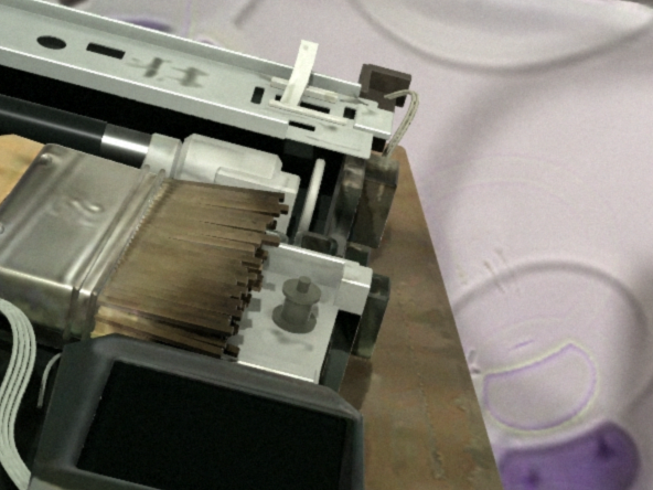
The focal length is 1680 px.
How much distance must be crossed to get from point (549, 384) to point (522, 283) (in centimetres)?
5.8

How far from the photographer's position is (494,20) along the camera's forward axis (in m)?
0.639

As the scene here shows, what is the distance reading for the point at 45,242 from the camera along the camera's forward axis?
0.370 metres

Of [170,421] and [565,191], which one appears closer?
[170,421]

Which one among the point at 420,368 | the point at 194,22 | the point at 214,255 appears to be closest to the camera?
the point at 214,255

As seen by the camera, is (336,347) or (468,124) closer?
(336,347)

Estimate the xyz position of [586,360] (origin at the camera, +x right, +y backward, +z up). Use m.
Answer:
(0.113, -0.734, -0.050)

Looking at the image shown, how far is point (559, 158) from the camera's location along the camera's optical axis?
67.6 cm

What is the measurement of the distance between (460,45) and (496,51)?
1.5 centimetres

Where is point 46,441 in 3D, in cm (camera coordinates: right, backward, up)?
(-5.3, -32.1, -3.8)

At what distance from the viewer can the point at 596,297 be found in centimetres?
71.6

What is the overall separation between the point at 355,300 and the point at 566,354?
333 mm

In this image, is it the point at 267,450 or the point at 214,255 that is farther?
the point at 214,255

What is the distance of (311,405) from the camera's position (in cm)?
35.1

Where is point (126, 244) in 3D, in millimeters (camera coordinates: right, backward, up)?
(-45, -378, 0)

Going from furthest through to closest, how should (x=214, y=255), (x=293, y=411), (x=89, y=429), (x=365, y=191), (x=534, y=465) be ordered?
(x=534, y=465), (x=365, y=191), (x=214, y=255), (x=293, y=411), (x=89, y=429)

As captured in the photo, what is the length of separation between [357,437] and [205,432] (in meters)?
0.032

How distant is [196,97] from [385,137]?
0.056 meters

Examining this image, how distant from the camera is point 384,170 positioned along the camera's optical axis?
47.7cm

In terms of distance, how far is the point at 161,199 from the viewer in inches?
15.73

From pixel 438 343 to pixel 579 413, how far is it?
22.5cm

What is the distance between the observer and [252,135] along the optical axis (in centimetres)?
48.6

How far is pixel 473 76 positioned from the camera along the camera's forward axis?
0.651 m
